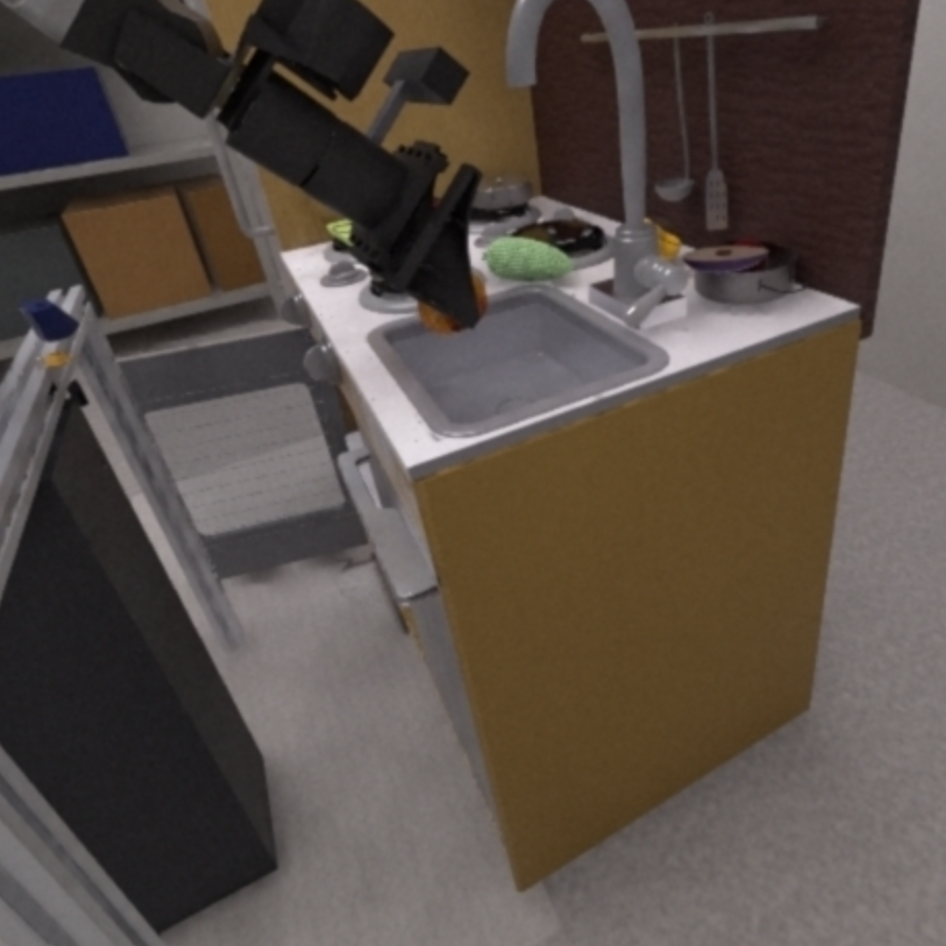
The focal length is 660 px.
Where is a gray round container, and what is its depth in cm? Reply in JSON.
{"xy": [769, 281], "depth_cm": 54.4}
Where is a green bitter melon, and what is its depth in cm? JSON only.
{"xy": [511, 255], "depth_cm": 64.2}
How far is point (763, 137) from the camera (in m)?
0.574
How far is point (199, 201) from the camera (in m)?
1.918
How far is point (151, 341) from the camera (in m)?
2.049
